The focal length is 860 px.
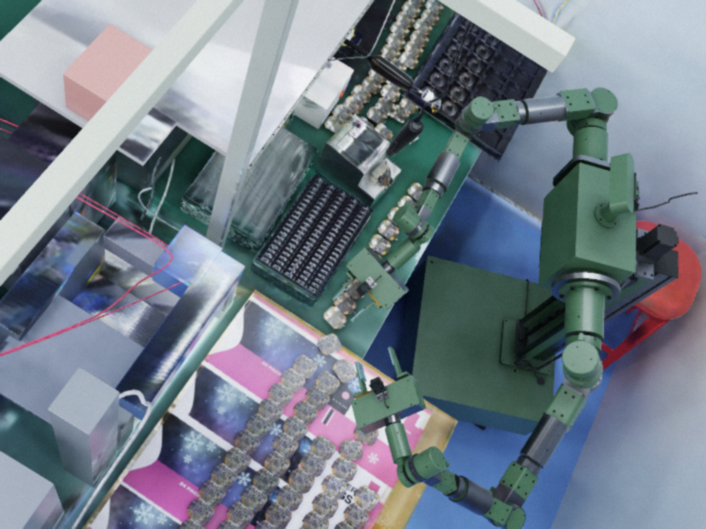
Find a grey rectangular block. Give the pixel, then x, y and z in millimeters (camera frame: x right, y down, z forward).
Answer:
(93, 423), at (-432, 265, 1426)

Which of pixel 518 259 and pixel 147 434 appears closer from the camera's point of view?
pixel 147 434

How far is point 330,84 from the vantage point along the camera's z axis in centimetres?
241.3

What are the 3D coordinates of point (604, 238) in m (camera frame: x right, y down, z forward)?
(0.617, -0.064, 2.104)

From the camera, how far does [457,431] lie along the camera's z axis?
308.9cm

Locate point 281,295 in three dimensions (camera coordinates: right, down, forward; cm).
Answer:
(-18.7, 8.1, 225.0)

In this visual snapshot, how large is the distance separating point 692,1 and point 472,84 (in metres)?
0.658

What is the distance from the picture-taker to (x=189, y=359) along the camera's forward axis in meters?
2.121

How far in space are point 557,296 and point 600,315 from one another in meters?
0.140

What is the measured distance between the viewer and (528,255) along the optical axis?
136.00 inches

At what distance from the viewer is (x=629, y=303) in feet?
8.113

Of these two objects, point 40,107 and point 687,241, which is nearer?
point 40,107

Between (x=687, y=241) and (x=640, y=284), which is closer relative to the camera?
(x=640, y=284)

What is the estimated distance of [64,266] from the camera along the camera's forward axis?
1867 mm

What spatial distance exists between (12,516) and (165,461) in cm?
58.0

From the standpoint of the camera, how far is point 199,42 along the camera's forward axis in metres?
1.023

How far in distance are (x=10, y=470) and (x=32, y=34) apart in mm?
942

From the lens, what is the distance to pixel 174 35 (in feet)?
3.316

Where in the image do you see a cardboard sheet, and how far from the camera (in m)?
(189, 456), 1.993 m
